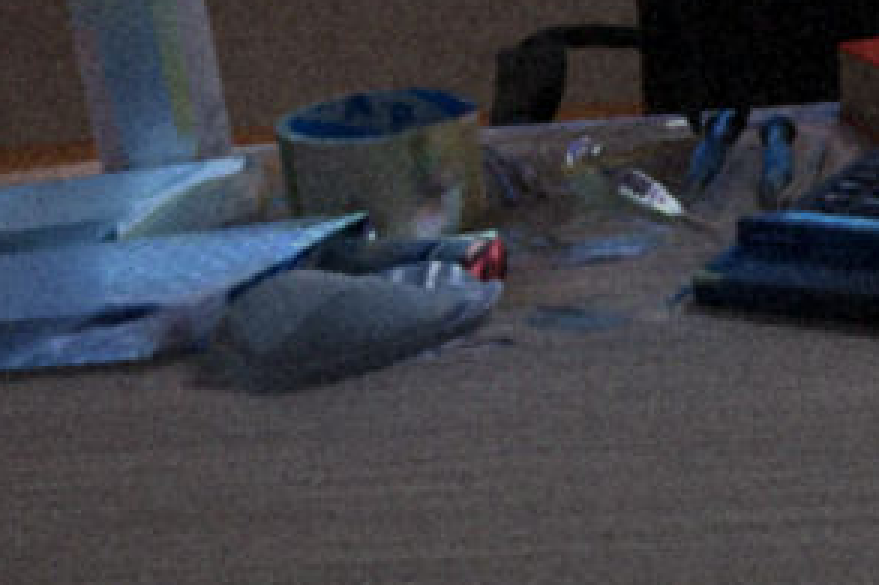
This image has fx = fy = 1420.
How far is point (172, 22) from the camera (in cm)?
67.5
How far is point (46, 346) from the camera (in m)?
0.532
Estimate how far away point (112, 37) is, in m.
0.670
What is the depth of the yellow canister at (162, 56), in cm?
68.3
